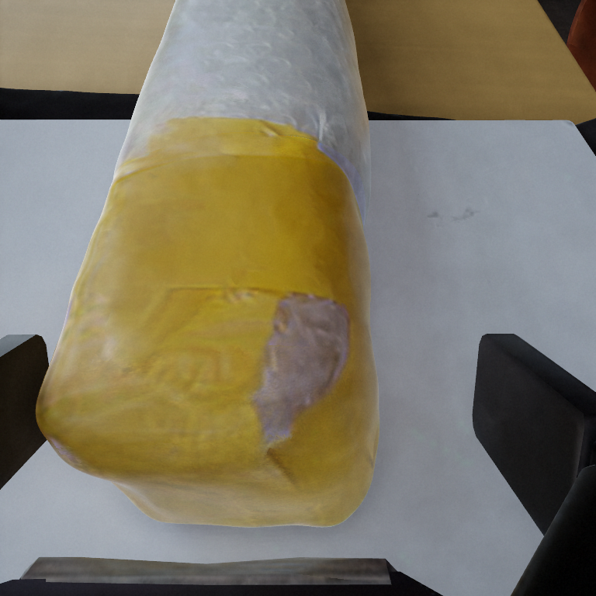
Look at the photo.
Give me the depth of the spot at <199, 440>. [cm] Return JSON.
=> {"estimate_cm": 8.0}
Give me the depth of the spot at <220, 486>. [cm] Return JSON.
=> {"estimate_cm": 8.9}
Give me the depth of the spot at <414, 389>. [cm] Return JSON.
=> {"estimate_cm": 15.0}
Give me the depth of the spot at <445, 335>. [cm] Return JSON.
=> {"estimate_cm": 16.2}
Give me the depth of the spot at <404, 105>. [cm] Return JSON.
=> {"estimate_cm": 28.3}
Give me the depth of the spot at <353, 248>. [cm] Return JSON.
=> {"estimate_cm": 11.3}
